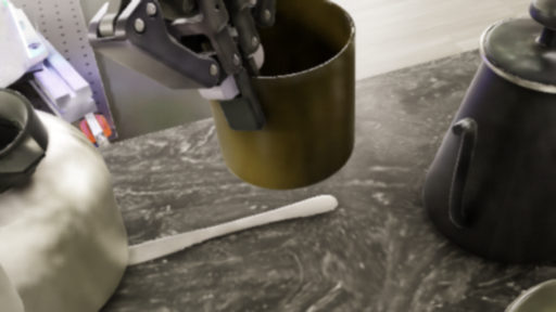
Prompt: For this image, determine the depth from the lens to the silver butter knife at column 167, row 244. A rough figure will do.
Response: approximately 51 centimetres

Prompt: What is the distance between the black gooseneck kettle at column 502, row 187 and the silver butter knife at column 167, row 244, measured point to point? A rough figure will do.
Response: approximately 27 centimetres

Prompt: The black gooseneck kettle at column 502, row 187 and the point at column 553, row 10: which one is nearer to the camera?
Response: the point at column 553, row 10

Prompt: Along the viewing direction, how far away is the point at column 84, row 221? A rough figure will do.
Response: approximately 41 centimetres

